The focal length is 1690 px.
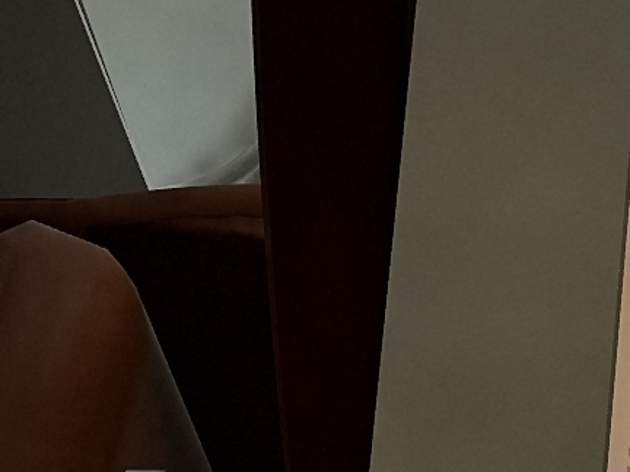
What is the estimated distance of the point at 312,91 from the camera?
20.7cm

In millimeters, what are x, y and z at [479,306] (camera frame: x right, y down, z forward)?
(17, 8, 179)

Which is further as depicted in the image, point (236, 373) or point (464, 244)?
point (236, 373)

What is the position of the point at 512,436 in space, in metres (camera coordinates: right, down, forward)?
(0.021, 0.021, 0.176)

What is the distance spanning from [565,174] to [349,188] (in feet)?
0.130

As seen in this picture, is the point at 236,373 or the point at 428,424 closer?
the point at 428,424

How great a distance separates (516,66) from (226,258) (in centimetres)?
101.8

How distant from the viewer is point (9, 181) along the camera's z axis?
5.022 ft

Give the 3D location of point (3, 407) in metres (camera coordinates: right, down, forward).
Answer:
(-0.193, 0.106, 1.057)

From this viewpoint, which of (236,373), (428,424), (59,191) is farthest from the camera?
(59,191)

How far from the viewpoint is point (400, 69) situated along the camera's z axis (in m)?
0.203

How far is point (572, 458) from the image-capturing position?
0.174 metres

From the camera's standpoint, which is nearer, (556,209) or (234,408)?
(556,209)

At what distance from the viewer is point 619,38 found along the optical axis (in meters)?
0.180

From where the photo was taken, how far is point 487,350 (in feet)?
0.584

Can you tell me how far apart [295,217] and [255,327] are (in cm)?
100.3

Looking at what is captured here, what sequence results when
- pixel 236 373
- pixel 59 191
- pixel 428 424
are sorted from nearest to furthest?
pixel 428 424, pixel 236 373, pixel 59 191

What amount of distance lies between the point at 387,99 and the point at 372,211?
15 millimetres

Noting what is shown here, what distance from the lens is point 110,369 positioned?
1102 mm

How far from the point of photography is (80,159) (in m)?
1.699

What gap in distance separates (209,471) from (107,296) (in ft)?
0.842

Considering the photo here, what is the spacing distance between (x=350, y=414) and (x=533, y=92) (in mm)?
65

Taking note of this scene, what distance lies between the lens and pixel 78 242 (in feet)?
3.737
